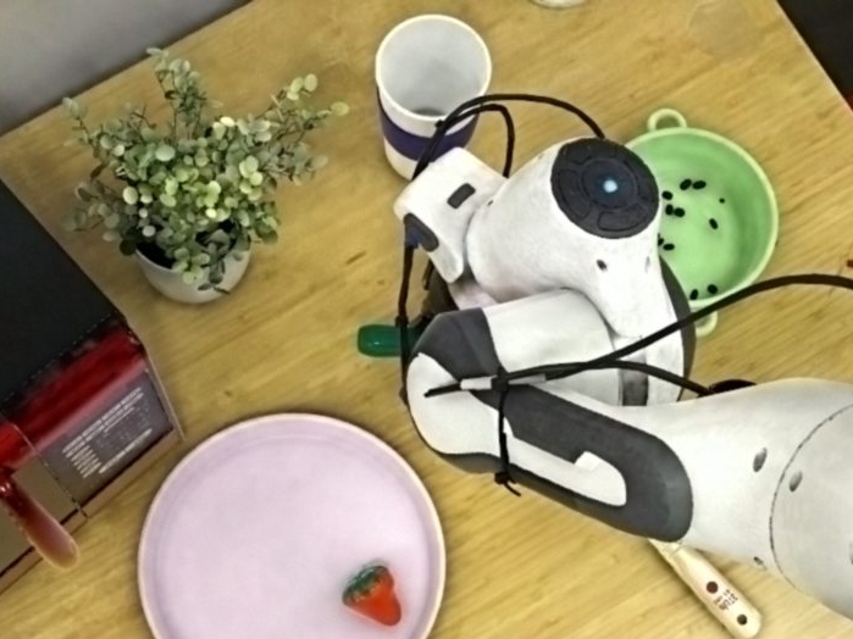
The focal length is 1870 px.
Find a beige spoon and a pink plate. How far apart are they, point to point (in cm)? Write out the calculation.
Beige spoon: pixel (747, 617), depth ≈ 150.6 cm
Pink plate: pixel (216, 581), depth ≈ 150.5 cm
Offset across the image ≈ 42.9 cm
Depth offset = 150.6 - 150.5 = 0.1 cm
Distance = √(offset across the image² + depth offset²) = √(42.9² + 0.1²) = 42.9 cm
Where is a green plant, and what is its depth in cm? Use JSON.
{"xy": [190, 196], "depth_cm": 138.6}
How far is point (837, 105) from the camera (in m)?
1.611
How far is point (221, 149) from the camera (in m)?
1.408
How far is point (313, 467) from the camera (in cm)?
152.7
